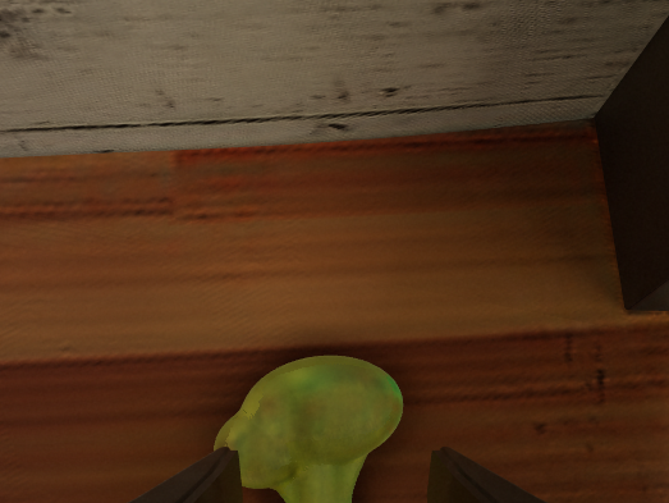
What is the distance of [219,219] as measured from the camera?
18.3 cm

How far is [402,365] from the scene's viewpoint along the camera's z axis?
17.4 centimetres

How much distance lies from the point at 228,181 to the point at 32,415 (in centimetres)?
6.6

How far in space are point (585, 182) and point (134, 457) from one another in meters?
0.117

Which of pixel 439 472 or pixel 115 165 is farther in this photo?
pixel 115 165

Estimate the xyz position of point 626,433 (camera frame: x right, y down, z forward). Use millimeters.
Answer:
(61, 38, 171)

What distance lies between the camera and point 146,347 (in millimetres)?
174

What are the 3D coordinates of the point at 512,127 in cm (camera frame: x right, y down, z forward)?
(4.2, -2.9, 19.0)

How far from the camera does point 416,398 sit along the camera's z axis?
0.565 ft

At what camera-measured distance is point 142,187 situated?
0.185 m

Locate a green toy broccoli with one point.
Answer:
(297,431)

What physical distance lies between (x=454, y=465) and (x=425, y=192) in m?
0.093

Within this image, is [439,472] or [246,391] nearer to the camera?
[439,472]

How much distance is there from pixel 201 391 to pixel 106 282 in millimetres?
32

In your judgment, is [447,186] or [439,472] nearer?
[439,472]

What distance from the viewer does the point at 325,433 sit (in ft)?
0.483

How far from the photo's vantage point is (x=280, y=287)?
0.585 ft

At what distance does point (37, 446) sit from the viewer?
0.551ft
